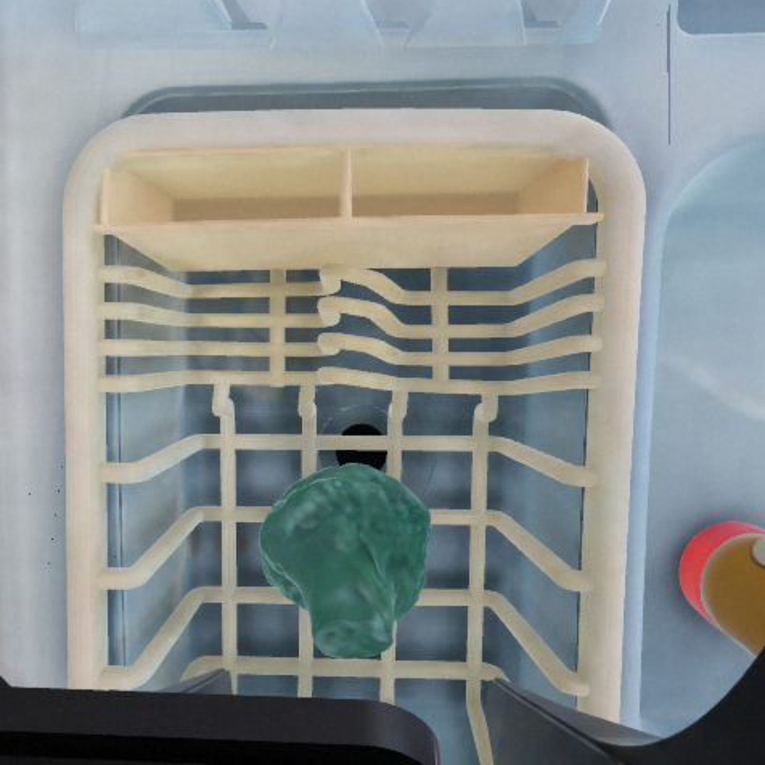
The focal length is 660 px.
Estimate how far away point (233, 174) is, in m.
0.167
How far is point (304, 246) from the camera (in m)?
0.168
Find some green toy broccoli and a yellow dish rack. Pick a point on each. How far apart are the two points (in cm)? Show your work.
Green toy broccoli: pixel (362, 556), depth ≈ 16.6 cm
Yellow dish rack: pixel (537, 171), depth ≈ 16.9 cm
Offset across the image ≈ 10.7 cm
Depth offset = 16.9 − 16.6 = 0.3 cm
Straight-line distance = √(offset across the image² + depth offset²) = √(10.7² + 0.3²) = 10.7 cm
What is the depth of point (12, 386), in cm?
16.4
